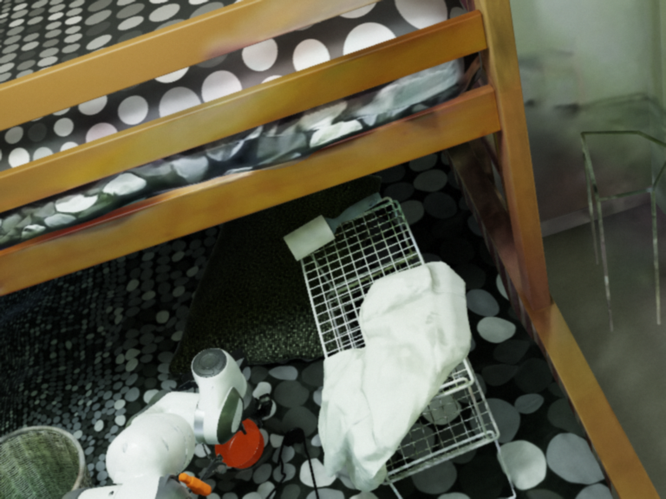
Is the white bedsheet at pixel column 427, row 318 further away from the camera than the lint roller at pixel column 321, row 227?
=> no
I need to know: is pixel column 193, row 349 nearer the camera than the white wire rack at pixel column 407, row 475 is?
=> no
Along the viewing direction, how far away is the black hanger at pixel column 291, row 439?
=> 1.98 m
Depth reading at pixel column 622, row 306?
=> 2.98 m
Pixel column 95, row 45 — depth?
=> 1.70 m
closer one? pixel column 57, row 359 / pixel column 257, row 198
=> pixel column 257, row 198
Please report the distance between the lens and pixel column 53, row 482.
=> 1.96 m
